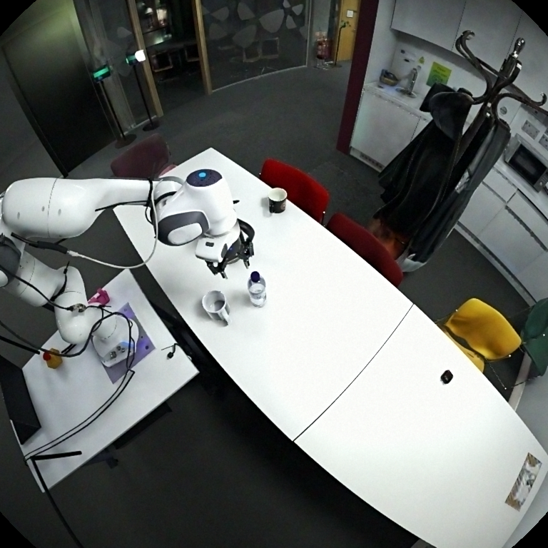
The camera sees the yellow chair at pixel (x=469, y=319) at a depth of 102 cm.
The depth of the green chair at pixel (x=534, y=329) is 102 cm.
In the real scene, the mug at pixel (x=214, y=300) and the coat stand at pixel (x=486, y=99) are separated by 141 cm, point to point.
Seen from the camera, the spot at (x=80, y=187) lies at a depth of 33 cm.
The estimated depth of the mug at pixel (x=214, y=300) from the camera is 96 cm.
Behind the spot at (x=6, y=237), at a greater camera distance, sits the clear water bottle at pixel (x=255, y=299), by 63 cm.
